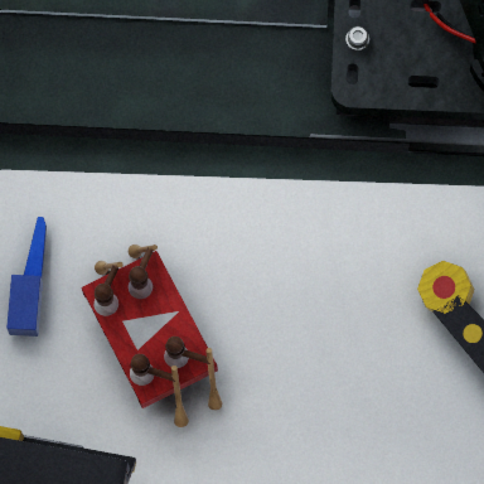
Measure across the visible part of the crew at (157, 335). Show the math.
Actual size ≈ 4.0 cm
Opposite edges: (116, 357), (192, 317)
Apparent size = √((192 − 116)² + (357 − 317)²) = 86 px
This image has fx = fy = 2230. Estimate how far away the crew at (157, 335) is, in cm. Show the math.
Distance = focal length × actual size ÷ apparent size = 2230 × 4.0 ÷ 86 = 103.7 cm
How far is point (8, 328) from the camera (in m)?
1.061
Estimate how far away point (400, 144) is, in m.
1.106
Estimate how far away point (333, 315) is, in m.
1.079
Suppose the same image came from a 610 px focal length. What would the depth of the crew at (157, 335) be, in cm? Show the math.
Distance = focal length × actual size ÷ apparent size = 610 × 4.0 ÷ 86 = 28.4 cm
